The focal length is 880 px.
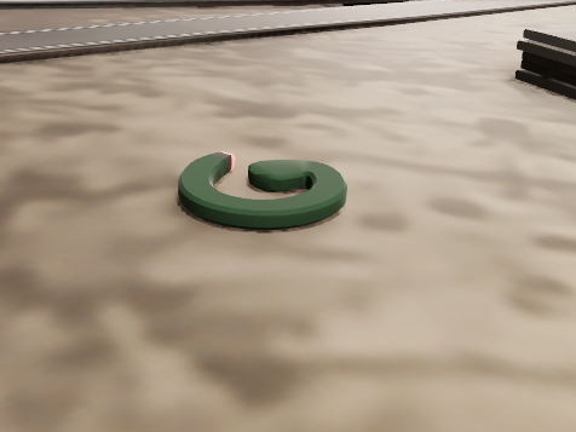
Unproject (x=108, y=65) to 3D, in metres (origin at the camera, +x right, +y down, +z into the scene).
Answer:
(-0.061, -0.051, 0.298)

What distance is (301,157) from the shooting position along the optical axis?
0.720 ft

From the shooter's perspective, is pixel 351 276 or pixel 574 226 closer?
pixel 351 276

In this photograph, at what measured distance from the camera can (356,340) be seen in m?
0.139

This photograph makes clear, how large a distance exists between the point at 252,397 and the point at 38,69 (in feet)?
0.640

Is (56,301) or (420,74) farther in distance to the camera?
(420,74)

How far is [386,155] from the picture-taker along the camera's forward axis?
0.226 meters

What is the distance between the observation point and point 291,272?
0.524 ft

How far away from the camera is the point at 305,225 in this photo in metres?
0.180

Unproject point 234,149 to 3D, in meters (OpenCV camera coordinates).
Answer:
(-0.014, -0.017, 0.222)

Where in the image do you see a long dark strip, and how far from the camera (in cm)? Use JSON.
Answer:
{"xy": [559, 82], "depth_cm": 30.4}

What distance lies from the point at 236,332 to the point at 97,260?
0.035 meters

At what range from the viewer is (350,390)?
12.6 cm

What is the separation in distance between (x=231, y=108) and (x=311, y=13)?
0.528ft

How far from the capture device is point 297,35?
1.226 feet

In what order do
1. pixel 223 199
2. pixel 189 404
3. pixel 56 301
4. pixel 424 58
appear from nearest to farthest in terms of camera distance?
pixel 189 404 < pixel 56 301 < pixel 223 199 < pixel 424 58

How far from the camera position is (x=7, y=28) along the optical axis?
34.6 centimetres

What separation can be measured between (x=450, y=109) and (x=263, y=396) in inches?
6.78

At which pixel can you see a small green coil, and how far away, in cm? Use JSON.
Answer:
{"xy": [263, 173], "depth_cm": 19.4}
